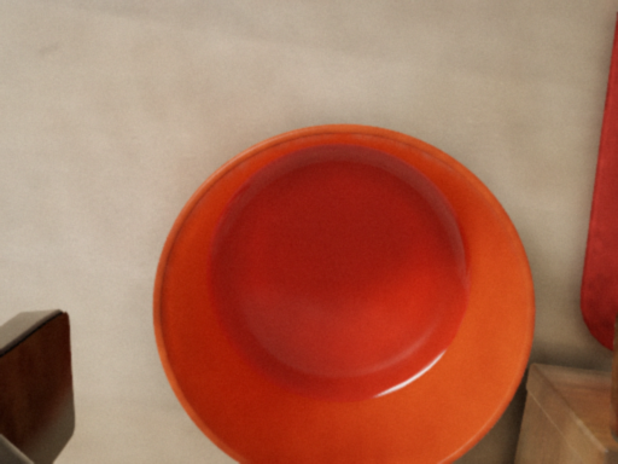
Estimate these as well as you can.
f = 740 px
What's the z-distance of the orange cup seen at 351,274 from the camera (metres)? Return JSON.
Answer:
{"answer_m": 0.181}
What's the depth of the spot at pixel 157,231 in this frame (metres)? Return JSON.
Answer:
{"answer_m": 0.191}
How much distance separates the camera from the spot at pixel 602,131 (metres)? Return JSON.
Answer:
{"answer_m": 0.185}
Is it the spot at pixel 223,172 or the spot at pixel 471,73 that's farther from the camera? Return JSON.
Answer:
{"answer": "spot at pixel 471,73"}
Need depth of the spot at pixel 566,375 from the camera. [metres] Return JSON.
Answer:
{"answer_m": 0.188}
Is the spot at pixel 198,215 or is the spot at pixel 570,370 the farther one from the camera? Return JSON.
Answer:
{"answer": "spot at pixel 570,370"}
